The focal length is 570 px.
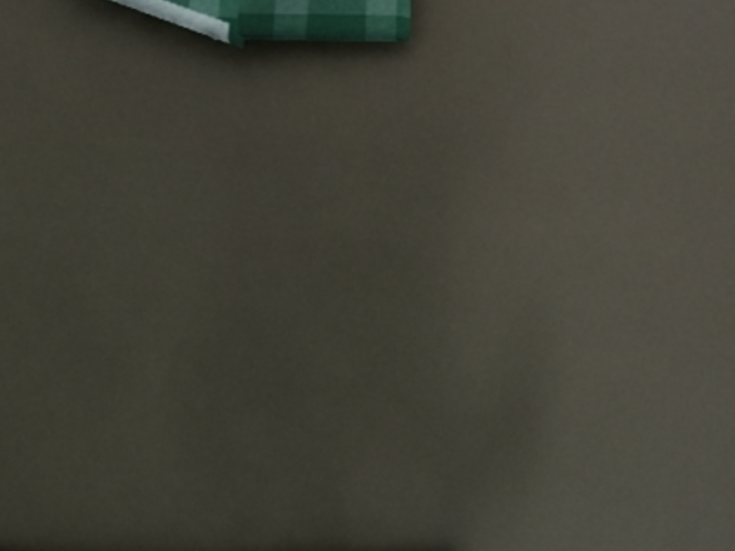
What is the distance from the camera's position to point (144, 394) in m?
0.245

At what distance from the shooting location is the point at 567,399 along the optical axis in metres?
0.213

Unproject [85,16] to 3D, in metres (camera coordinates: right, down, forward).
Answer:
(-0.132, -0.125, 0.286)

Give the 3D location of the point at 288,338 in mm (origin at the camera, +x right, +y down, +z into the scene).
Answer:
(-30, 25, 238)

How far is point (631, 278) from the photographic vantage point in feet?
0.709

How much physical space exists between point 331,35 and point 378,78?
27mm

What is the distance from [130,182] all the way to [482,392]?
6.95 inches

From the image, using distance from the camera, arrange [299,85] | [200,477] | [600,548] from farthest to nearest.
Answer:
[299,85]
[200,477]
[600,548]

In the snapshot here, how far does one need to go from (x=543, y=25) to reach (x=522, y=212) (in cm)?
9.0

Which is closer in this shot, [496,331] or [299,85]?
[496,331]

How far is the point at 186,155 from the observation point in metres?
0.262

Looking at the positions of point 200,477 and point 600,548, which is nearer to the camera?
point 600,548

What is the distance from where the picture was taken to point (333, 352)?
233 millimetres

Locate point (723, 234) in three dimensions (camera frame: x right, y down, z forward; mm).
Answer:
(145, -17, 212)

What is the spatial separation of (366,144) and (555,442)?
145 millimetres

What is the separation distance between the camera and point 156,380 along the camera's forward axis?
0.803 feet

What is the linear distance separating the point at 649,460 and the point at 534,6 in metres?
0.200

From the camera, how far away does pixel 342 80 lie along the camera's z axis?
10.07 inches

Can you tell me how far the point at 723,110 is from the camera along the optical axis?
221 millimetres

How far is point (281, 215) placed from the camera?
249 millimetres

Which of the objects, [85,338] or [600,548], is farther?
[85,338]

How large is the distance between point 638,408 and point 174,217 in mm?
206

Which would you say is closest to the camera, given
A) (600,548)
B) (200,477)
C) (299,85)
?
(600,548)
